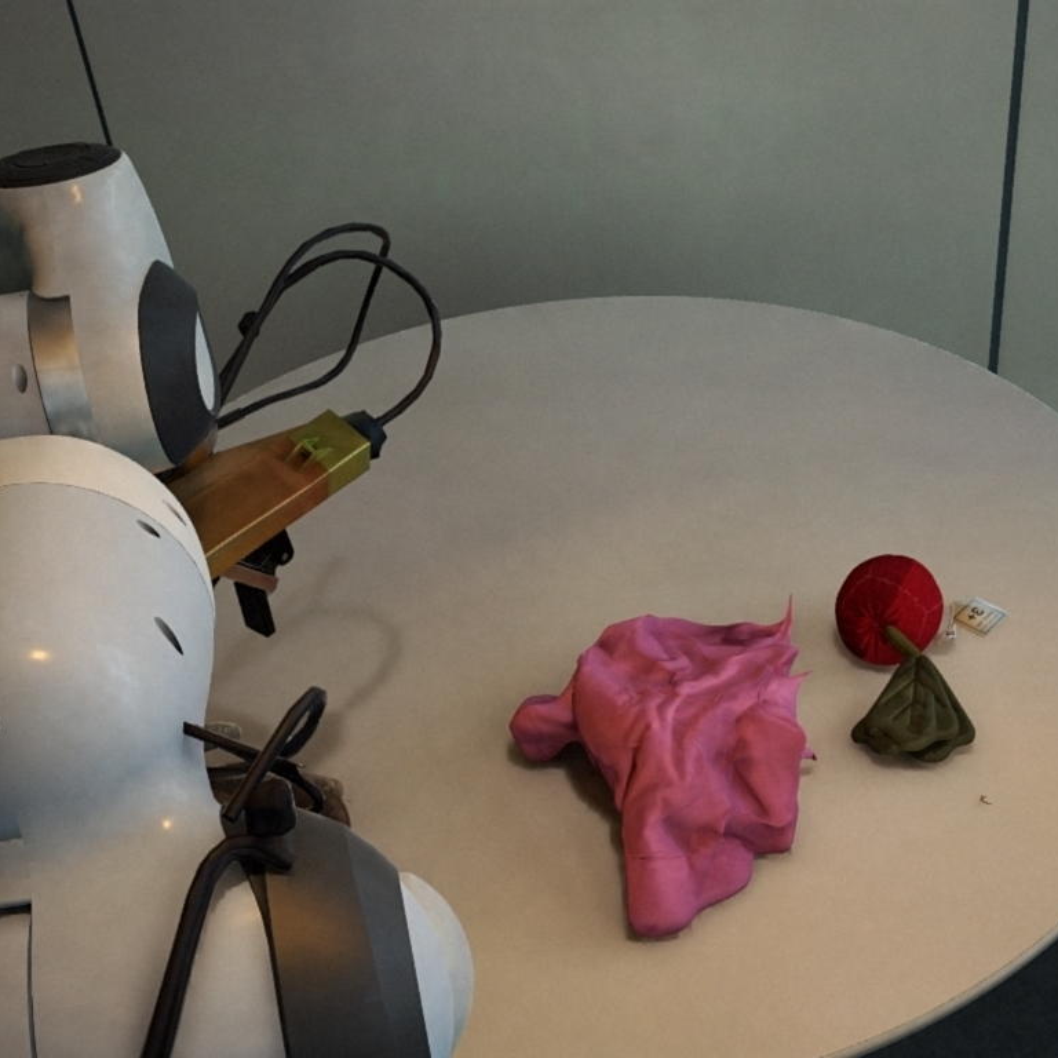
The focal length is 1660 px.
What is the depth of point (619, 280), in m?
1.92
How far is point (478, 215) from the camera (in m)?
1.88
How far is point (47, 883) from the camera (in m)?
0.47
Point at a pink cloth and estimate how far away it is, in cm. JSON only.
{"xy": [701, 728], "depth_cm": 106.3}
